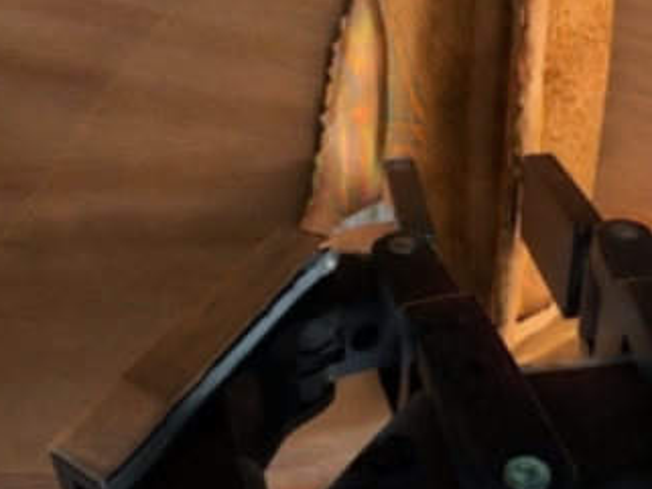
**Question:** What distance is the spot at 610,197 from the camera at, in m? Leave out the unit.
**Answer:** 0.257

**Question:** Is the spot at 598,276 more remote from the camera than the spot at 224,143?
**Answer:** No

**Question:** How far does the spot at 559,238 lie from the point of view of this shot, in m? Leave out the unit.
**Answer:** 0.143

